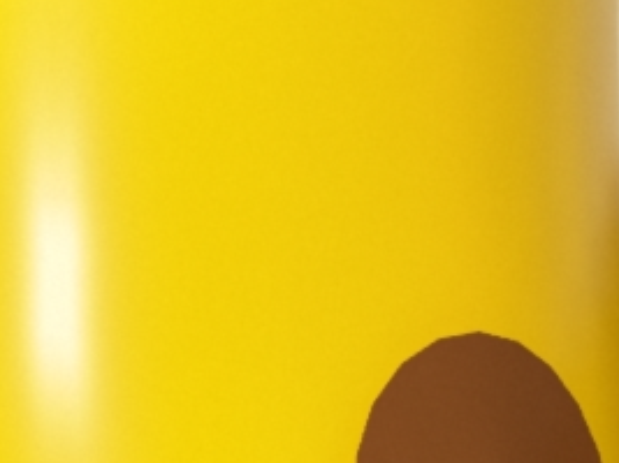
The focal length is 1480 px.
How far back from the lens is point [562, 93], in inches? Roughly 2.3 in from the viewpoint.
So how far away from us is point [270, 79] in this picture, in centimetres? Its depth is about 5.1 cm.
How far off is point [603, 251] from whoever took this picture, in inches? It's about 2.3 in away.
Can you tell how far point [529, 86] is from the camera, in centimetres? The depth is 5.7 cm.
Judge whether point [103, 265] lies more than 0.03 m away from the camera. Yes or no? Yes
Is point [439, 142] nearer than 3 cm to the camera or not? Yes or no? No
